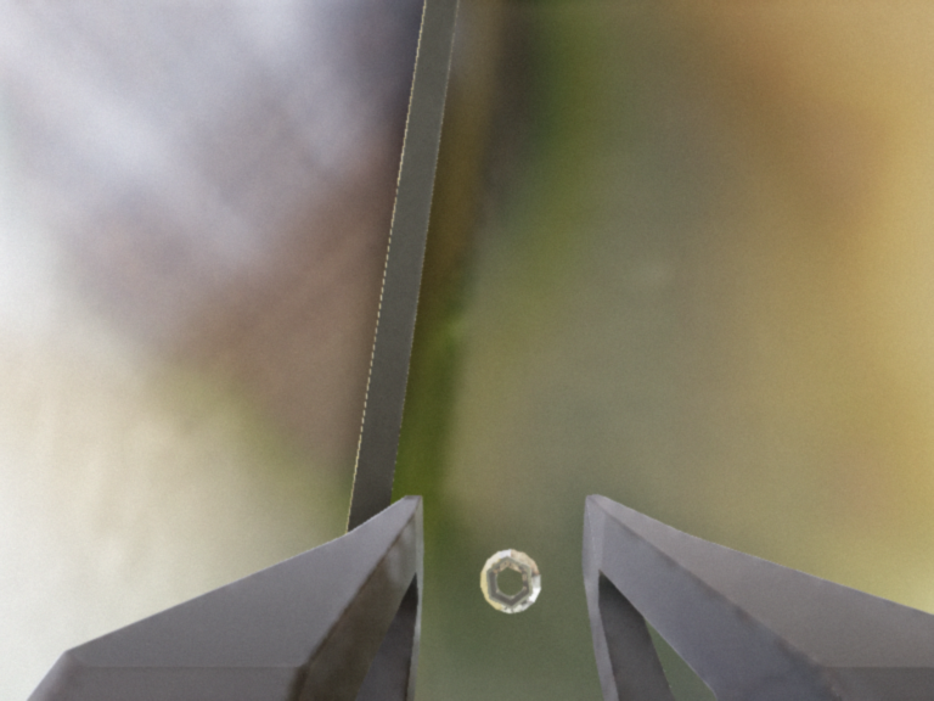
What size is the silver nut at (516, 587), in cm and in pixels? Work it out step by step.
Physical size ≈ 1.1 cm
Edges: (488, 559), (532, 603)
Size in the image = √((532 - 488)² + (603 - 559)²) = 62 px
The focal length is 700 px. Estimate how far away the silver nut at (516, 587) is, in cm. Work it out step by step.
Distance from the camera = focal length · physical size / size in the image = 700 · 1.1 / 62 = 12.4 cm
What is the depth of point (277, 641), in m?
0.052
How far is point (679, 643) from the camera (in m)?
0.074
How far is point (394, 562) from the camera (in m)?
0.085
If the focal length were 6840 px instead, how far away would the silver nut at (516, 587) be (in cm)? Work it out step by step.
Distance from the camera = focal length · physical size / size in the image = 6840 · 1.1 / 62 = 121.4 cm
